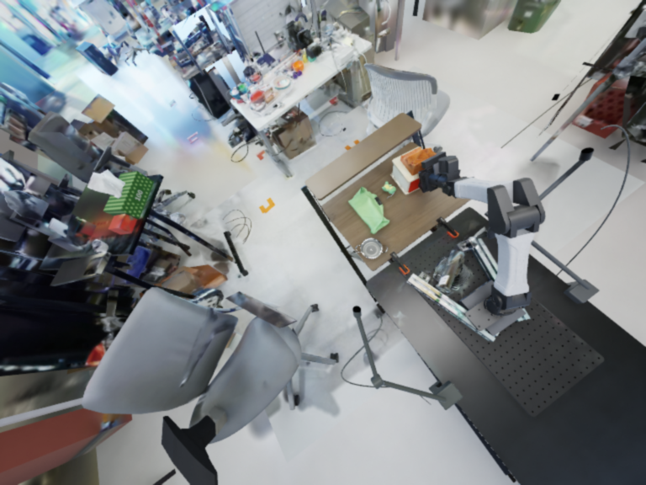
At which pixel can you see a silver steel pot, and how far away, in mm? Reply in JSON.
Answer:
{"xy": [375, 247], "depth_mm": 974}

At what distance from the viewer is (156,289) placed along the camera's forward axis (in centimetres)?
75.3

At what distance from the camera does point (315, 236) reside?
186.1 cm

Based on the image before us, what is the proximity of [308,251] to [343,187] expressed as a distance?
707 millimetres

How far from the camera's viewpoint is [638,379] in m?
0.635

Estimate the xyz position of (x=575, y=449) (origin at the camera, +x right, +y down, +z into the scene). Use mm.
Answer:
(751, 613, 613)

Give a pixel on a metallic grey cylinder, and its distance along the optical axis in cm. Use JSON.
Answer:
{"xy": [452, 270], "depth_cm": 80.6}

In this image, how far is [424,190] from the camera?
3.032 feet

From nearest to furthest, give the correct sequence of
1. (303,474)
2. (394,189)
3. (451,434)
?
(394,189) → (451,434) → (303,474)

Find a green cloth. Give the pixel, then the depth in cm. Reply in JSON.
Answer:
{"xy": [360, 202], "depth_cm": 106.0}

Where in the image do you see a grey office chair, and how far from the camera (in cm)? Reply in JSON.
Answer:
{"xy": [180, 370], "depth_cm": 91.0}

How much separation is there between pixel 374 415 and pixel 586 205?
6.828 feet

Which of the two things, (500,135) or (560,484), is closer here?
(560,484)

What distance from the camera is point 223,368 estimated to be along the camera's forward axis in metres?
1.090

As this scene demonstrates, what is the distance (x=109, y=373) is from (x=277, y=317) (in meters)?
0.561

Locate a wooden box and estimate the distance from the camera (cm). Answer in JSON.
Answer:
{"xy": [407, 185], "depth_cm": 97.7}

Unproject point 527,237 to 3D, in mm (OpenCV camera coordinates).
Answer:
(522, -14, 526)

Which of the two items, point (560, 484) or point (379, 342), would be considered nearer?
point (560, 484)

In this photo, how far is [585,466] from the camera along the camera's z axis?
1.962ft

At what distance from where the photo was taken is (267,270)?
1.841m

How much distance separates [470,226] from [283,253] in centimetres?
140.5

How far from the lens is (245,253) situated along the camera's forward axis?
6.427ft
